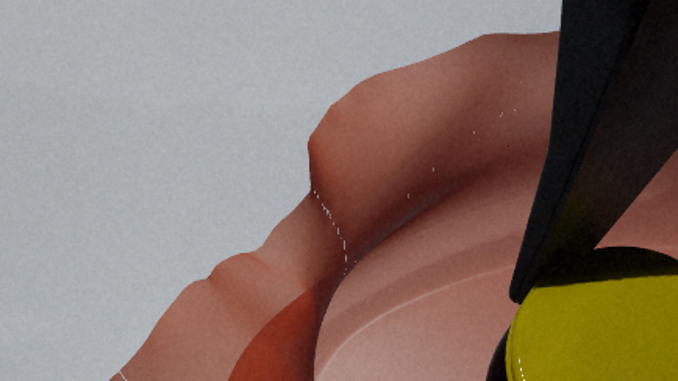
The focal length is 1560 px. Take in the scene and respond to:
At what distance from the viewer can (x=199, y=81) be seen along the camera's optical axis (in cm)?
50.7

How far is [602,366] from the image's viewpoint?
0.262 metres

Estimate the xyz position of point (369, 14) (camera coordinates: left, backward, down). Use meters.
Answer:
(-0.010, -0.510, -0.057)

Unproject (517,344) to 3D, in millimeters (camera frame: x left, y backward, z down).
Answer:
(-31, -266, 26)

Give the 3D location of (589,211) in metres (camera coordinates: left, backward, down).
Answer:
(-0.043, -0.265, 0.004)

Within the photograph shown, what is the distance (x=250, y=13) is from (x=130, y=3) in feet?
0.135

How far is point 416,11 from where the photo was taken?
0.508m

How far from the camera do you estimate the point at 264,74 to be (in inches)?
19.90

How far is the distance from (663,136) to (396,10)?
0.252 meters

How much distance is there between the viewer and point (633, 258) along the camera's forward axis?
27.0cm

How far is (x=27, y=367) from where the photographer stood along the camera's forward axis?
472mm

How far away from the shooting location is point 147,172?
0.495 metres

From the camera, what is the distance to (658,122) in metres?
0.259

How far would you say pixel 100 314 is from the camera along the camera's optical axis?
47.7cm
